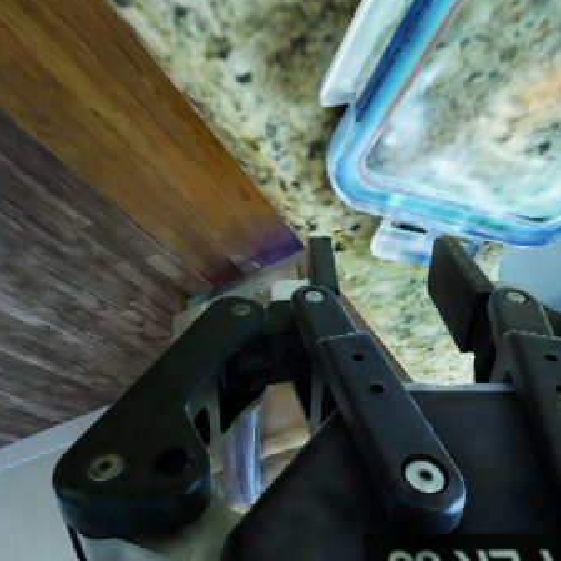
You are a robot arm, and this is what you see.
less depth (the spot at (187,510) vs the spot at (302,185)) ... The spot at (187,510)
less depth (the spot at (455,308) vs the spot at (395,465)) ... The spot at (395,465)
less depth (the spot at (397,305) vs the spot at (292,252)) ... The spot at (397,305)
